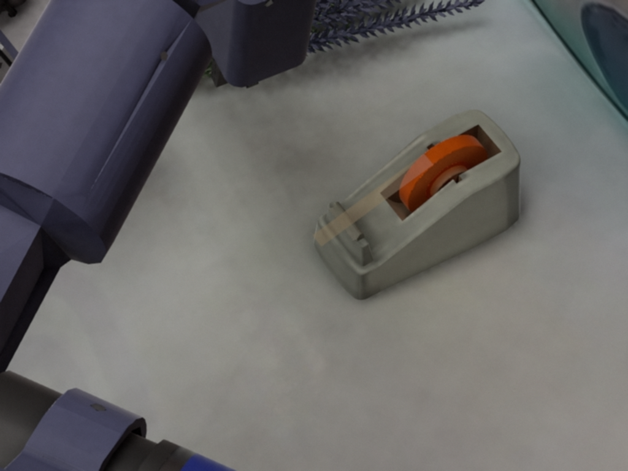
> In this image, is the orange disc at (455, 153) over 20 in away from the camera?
yes
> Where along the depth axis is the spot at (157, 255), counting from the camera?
41 in
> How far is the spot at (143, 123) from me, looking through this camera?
25 in
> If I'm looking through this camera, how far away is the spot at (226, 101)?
43 in
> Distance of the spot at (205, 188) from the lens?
42 in
